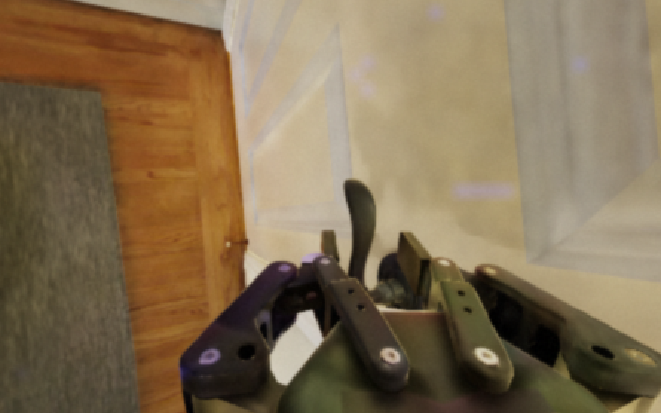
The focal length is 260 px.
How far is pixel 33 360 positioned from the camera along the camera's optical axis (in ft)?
2.456

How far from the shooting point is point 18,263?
0.742m

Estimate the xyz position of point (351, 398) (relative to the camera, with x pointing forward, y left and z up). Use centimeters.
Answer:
(6.3, -0.5, -4.7)

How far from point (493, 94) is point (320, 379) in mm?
175

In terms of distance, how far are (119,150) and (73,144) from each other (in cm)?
11.8

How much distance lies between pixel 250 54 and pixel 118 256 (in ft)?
2.544

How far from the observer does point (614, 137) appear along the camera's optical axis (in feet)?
0.394

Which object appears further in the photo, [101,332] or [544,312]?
[101,332]

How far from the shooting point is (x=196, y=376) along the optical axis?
6.5 cm

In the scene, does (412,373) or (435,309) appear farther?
(435,309)

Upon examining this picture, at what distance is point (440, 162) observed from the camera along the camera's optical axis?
195 millimetres

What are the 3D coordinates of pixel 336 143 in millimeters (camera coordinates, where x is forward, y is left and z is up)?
(338, -7, 82)

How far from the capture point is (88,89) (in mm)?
837

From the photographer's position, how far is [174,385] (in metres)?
0.915

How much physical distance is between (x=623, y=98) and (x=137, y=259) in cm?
112.5

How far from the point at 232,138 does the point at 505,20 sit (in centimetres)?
103.5

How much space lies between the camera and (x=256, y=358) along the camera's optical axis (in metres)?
0.070

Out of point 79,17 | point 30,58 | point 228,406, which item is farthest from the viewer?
point 79,17

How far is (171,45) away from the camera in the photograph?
0.954 m

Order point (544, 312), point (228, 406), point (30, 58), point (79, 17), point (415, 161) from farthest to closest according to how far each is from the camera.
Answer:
point (79, 17)
point (30, 58)
point (415, 161)
point (544, 312)
point (228, 406)

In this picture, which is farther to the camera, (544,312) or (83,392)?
(83,392)

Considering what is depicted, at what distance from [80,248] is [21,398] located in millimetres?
444

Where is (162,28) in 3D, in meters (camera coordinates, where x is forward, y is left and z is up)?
(0.943, 0.621, 0.655)
